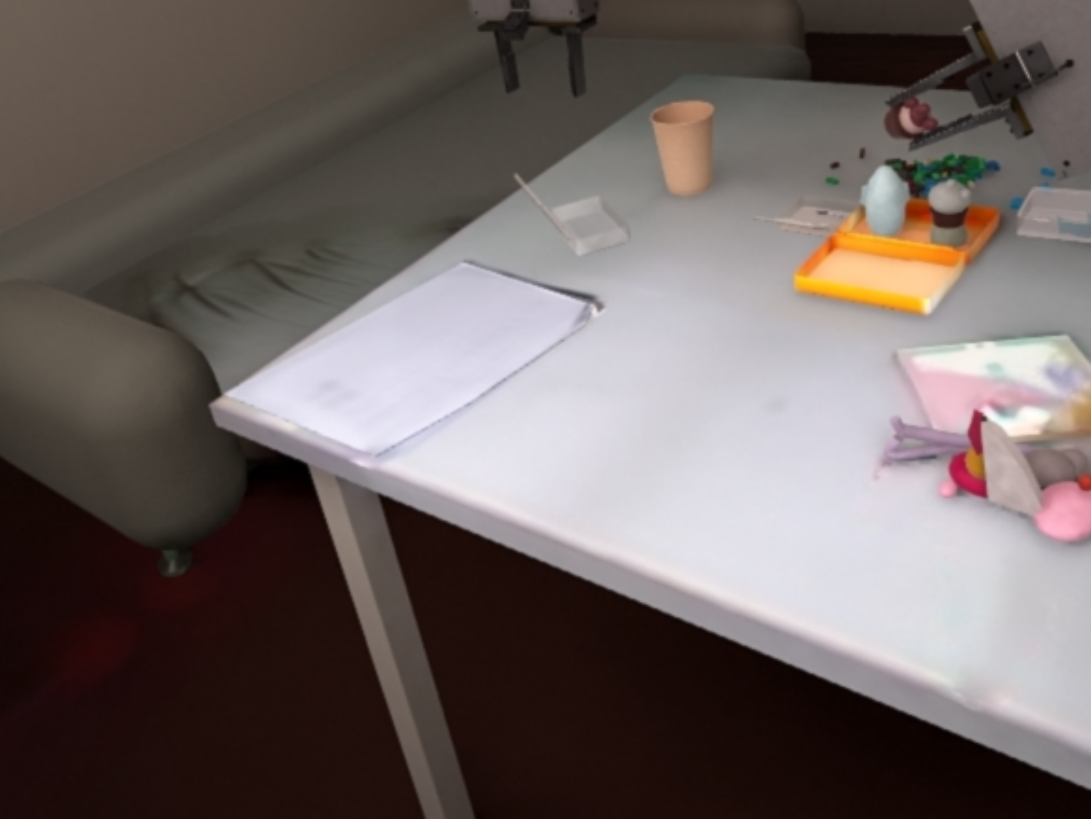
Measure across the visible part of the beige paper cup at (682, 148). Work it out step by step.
Actual size ≈ 11.4 cm
Edge pixels: (682, 100), (682, 195)
Size in pixels = 195 - 100 = 95 px
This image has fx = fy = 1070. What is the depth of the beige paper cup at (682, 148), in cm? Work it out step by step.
Depth = focal length · actual size / size in pixels = 1070 · 11.4 / 95 = 128.4 cm
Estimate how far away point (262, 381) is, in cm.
106.8
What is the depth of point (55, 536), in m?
2.171
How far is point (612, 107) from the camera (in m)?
2.558
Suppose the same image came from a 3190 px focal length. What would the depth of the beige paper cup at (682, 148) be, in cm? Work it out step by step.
Depth = focal length · actual size / size in pixels = 3190 · 11.4 / 95 = 382.8 cm
